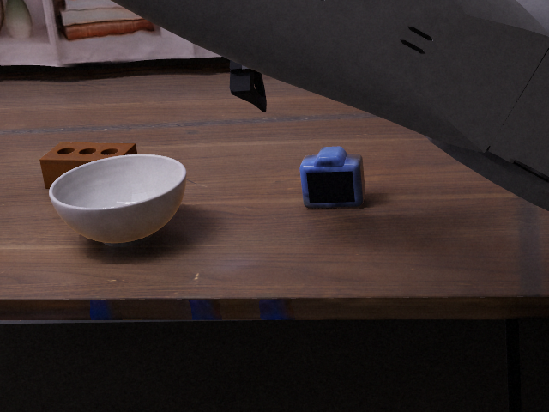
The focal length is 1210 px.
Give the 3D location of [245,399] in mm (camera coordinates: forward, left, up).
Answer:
(2565, 61, -410)

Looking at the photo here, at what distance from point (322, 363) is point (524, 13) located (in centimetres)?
213.0

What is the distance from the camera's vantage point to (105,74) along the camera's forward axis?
72.29 inches

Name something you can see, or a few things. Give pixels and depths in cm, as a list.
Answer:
- white bowl (111, 190): 132.1 cm

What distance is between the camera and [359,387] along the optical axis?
2559mm

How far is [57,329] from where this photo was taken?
2.942 metres

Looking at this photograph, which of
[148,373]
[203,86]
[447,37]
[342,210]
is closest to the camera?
[447,37]

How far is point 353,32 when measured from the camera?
0.556m

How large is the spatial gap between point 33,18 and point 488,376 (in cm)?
127.4

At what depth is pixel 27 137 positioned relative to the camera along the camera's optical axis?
1.608m

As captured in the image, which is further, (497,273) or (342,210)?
(342,210)

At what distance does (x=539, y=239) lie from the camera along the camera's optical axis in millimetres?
1172

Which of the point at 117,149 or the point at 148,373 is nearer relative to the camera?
the point at 117,149

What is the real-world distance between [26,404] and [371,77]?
2.209 metres

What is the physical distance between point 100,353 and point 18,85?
111.1cm

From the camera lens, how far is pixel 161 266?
1208 mm

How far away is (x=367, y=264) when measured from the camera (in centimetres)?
116.2

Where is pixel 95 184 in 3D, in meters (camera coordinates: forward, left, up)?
(1.317, 0.195, 0.023)
